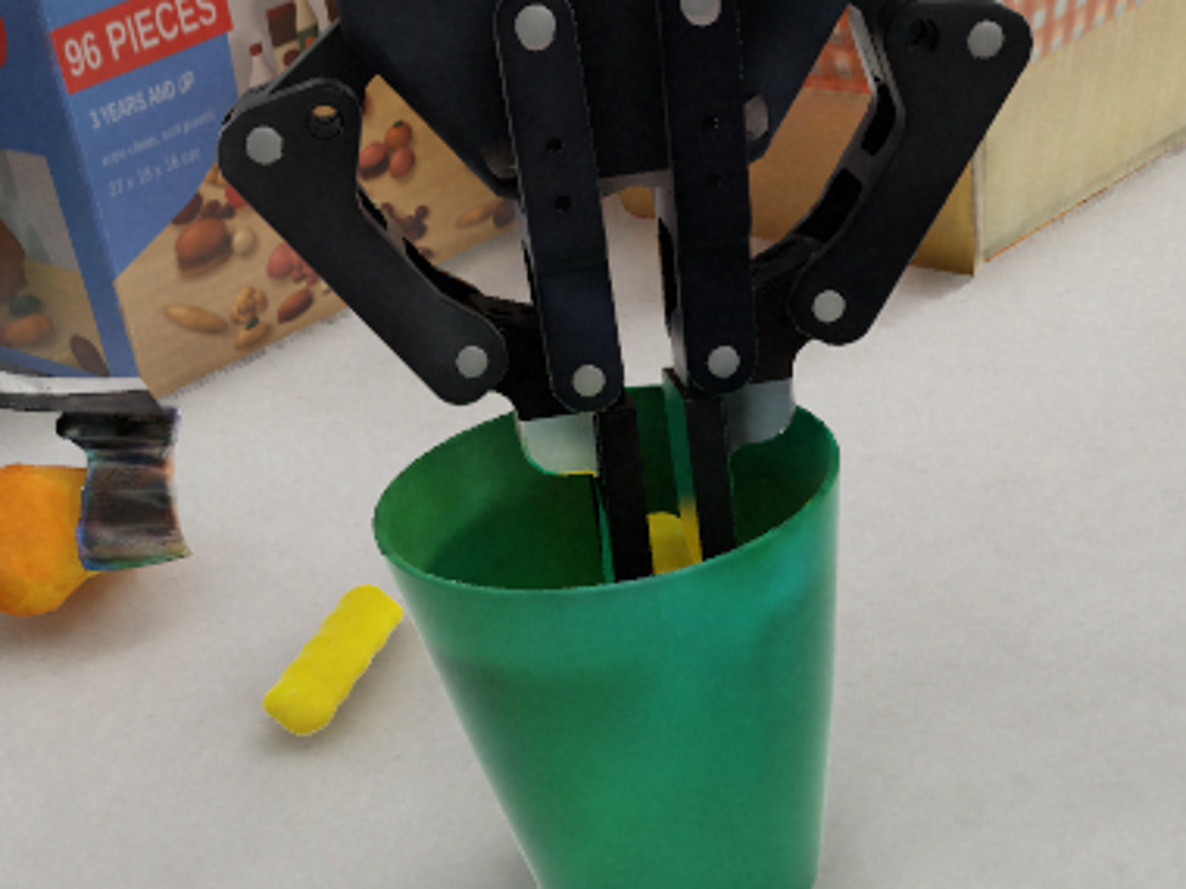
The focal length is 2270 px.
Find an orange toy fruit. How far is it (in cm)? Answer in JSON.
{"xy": [14, 566], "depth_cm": 54.2}
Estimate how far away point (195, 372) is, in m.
0.69
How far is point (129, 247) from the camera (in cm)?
66.1
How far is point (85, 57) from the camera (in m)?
0.64
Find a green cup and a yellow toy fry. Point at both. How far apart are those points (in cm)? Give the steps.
Green cup: pixel (656, 800), depth ≈ 37.4 cm
Yellow toy fry: pixel (369, 628), depth ≈ 51.3 cm
Offset in the image plane ≈ 6.1 cm
Depth offset = 51.3 - 37.4 = 13.9 cm
Straight-line distance = √(offset in the image plane² + depth offset²) = √(6.1² + 13.9²) = 15.2 cm
